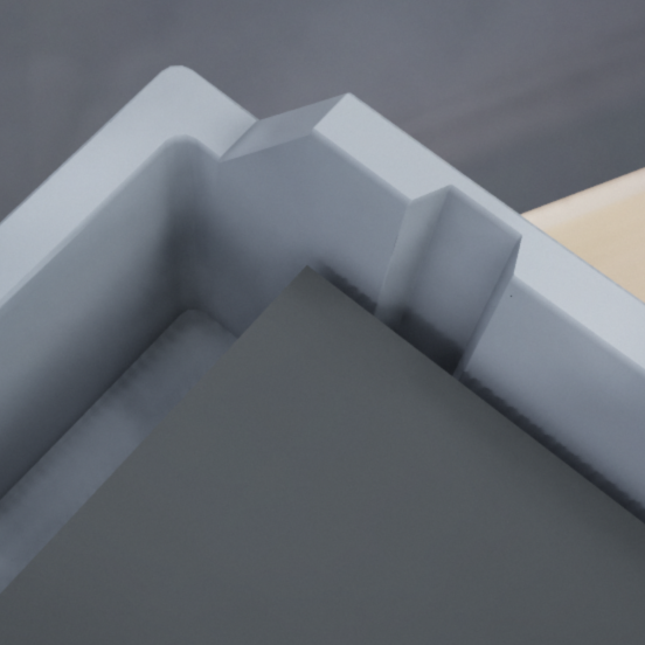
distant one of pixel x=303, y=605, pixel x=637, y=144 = pixel x=637, y=144
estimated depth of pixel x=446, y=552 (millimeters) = 359
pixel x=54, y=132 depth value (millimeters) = 1687
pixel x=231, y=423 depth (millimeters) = 369
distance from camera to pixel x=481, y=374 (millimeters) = 383
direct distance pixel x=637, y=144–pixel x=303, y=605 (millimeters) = 1491
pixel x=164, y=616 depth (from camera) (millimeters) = 347
